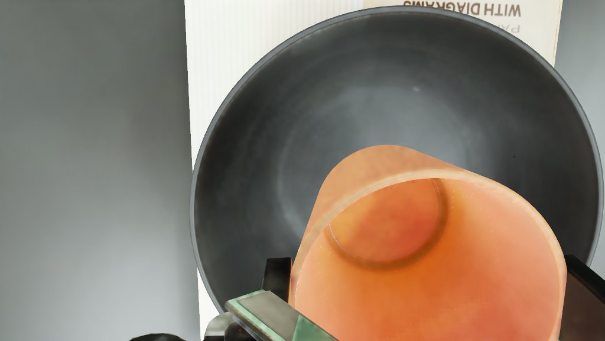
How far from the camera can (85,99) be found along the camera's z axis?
1.050ft

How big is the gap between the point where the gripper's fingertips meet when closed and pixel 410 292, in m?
0.048

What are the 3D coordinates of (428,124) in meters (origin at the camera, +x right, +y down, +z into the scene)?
(0.064, -0.023, 0.276)

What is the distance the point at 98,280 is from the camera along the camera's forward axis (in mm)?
349

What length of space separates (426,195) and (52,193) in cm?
23.3

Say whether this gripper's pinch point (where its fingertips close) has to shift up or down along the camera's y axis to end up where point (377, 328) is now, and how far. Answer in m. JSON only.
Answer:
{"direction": "down", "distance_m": 0.025}

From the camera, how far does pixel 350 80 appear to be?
266mm

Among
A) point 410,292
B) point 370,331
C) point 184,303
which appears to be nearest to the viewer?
point 370,331

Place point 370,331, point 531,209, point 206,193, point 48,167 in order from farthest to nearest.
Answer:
point 48,167 > point 206,193 > point 370,331 > point 531,209

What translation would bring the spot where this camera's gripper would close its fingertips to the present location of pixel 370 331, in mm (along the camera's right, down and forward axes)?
(-10, 25, 22)

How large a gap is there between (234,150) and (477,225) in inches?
4.50

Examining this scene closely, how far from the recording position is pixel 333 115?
0.902 ft

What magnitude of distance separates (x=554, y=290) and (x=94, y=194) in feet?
0.888

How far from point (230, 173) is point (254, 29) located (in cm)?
7.3

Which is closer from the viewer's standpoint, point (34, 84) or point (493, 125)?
point (493, 125)

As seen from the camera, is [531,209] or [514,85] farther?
[514,85]

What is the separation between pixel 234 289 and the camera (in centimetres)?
25.0

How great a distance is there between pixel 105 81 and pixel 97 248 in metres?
0.105

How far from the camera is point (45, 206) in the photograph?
0.337 metres

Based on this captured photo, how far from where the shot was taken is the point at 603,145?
1.077ft

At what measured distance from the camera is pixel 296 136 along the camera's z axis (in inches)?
10.88

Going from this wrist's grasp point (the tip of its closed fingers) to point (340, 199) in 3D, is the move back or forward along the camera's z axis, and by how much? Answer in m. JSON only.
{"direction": "back", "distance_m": 0.026}

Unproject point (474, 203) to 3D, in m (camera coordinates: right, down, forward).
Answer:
(0.061, 0.012, 0.191)

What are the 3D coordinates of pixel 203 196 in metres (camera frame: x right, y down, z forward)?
(-0.042, 0.011, 0.233)

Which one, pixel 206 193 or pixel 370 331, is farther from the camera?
pixel 206 193

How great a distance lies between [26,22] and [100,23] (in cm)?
4.1

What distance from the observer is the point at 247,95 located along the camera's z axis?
0.231 meters
